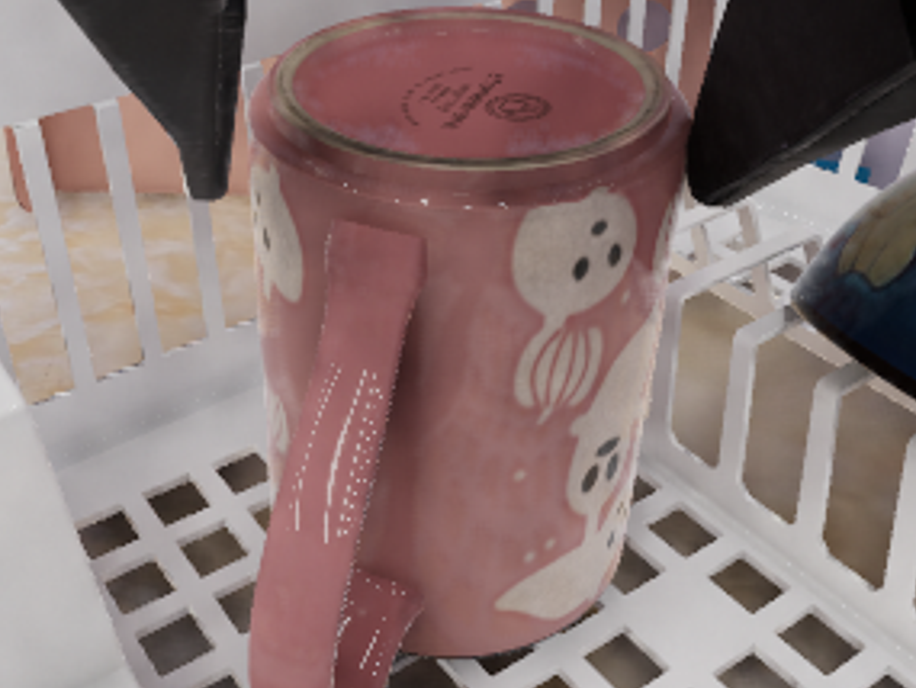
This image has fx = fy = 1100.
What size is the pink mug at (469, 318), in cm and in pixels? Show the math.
True size ~ 14.2 cm
Endpoints: (469, 6), (469, 659)
Apparent size = 659 - 6 = 653 px
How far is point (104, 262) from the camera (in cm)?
41.3
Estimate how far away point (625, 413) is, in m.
0.222
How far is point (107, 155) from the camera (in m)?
0.273
